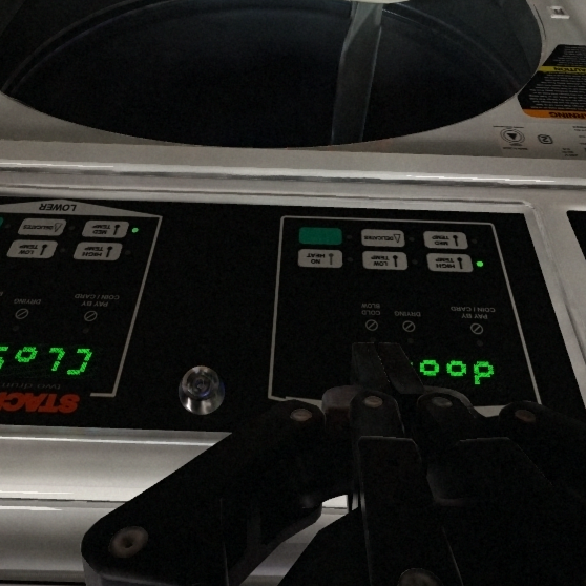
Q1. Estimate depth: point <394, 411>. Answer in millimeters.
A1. ~120mm

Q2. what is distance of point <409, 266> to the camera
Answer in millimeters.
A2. ~263mm

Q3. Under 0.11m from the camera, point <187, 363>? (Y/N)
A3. N

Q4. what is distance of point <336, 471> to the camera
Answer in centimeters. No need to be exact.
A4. ~12cm

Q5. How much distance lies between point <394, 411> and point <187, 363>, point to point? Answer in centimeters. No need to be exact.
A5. ~13cm

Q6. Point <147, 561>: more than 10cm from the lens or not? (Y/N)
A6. N

